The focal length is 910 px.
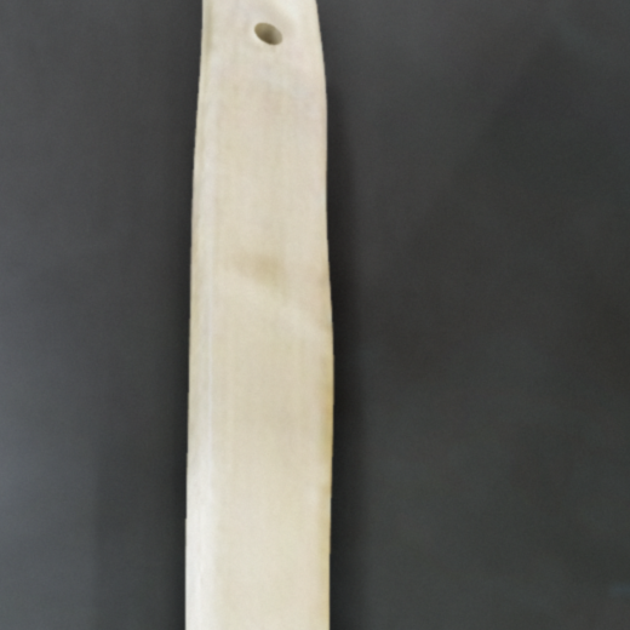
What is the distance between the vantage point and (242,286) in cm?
14.8

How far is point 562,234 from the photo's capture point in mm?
194

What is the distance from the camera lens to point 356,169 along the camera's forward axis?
0.196m

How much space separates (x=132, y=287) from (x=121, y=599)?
2.37 inches

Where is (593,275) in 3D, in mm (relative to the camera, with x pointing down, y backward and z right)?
(-7, -189, 55)

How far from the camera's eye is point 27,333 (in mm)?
163

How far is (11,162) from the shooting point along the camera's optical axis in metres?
0.184

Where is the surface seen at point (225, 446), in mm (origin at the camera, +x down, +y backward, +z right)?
(19, -131, -13)

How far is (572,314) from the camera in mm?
183

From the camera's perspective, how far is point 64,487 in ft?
0.483

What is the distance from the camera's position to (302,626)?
122mm

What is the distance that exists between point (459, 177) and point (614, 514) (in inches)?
3.04

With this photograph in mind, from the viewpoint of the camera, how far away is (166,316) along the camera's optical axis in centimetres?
16.9

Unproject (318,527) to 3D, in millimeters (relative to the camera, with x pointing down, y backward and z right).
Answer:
(31, -131, 0)
